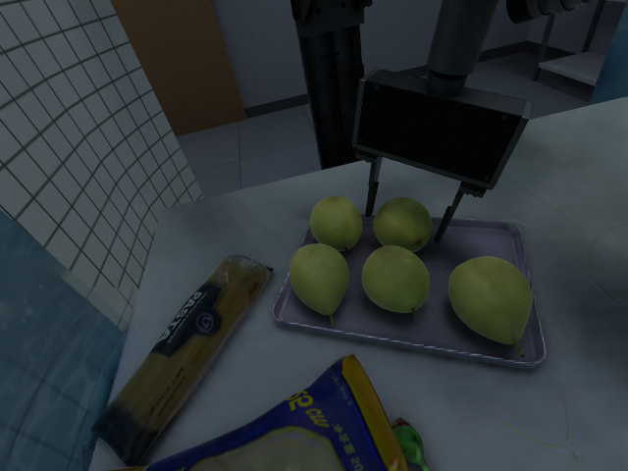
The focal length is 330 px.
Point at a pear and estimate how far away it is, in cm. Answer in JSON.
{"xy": [323, 264], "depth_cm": 37.8}
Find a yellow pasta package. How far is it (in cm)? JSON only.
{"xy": [145, 392], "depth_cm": 34.0}
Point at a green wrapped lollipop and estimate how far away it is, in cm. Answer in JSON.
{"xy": [411, 450], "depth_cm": 27.5}
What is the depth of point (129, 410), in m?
0.332
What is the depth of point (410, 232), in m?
0.414
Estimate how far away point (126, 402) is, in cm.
33.8
